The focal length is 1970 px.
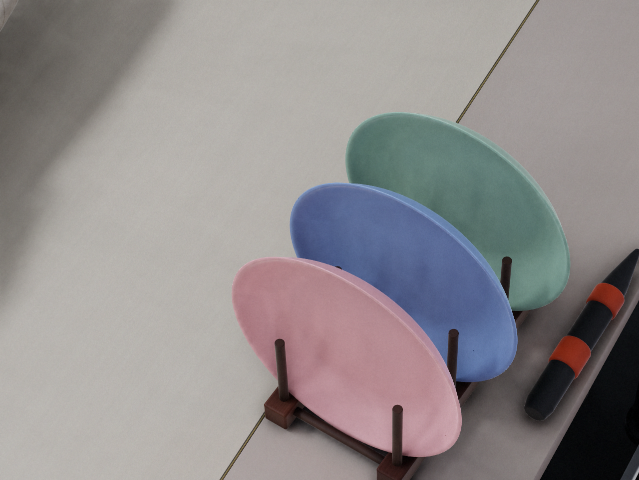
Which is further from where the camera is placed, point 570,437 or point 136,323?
point 570,437

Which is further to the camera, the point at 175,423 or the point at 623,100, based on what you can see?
the point at 623,100

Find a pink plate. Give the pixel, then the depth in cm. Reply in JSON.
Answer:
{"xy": [286, 299], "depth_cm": 144.7}

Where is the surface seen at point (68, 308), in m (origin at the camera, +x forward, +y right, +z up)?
(1.576, -0.201, -0.055)

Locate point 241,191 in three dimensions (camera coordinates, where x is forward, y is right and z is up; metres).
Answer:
(1.638, -0.065, 0.040)

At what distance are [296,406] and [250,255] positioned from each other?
157 millimetres

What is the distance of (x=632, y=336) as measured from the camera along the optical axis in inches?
96.80

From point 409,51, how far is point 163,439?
0.43m

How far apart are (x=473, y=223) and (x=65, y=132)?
38.1cm

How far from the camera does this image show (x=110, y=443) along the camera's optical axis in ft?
4.94

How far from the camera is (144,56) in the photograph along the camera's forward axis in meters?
1.73

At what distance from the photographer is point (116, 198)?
1637mm

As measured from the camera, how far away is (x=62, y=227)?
162.2cm

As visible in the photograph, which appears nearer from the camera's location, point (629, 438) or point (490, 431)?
point (490, 431)

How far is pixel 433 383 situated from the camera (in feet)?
4.62

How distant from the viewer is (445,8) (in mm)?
1747

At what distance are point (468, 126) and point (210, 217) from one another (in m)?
0.23

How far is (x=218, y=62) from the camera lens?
1.72 metres

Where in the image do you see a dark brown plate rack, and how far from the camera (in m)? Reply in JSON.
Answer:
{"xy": [399, 464], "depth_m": 1.461}
